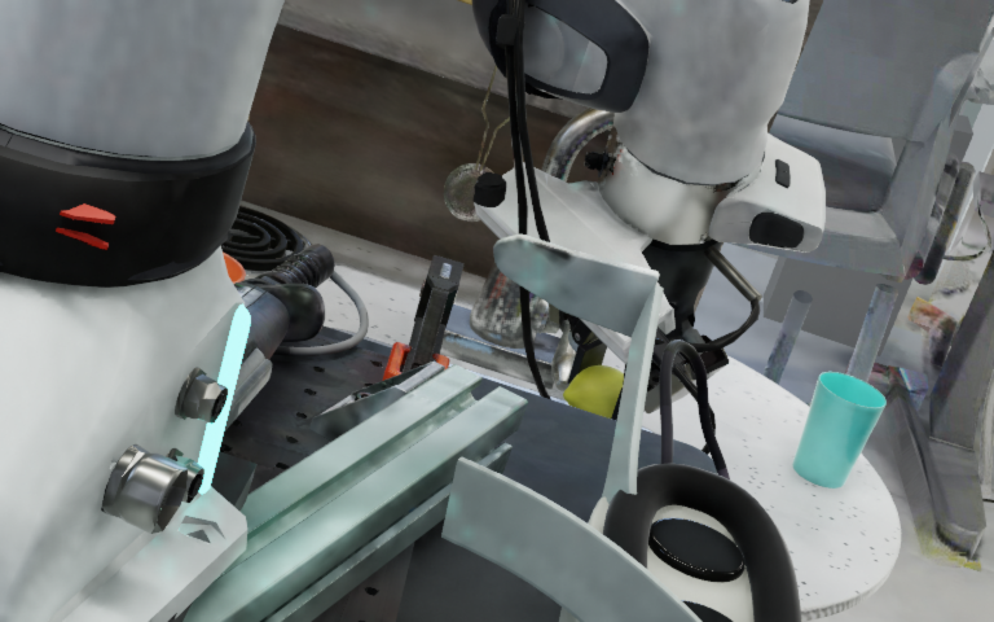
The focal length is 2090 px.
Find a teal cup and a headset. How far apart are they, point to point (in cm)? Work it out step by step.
Teal cup: at (850, 425), depth: about 138.7 cm
Headset: at (682, 569), depth: about 79.6 cm
Difference in the image plane: about 16.6 cm
Depth difference = 138.7 - 79.6 = 59.1 cm
Straight-line distance = sqrt(difference in the image plane^2 + depth difference^2) = sqrt(16.6^2 + 59.1^2) = 61.4 cm
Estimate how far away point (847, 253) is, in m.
2.209
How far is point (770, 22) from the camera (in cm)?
107.1
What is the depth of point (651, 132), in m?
1.133
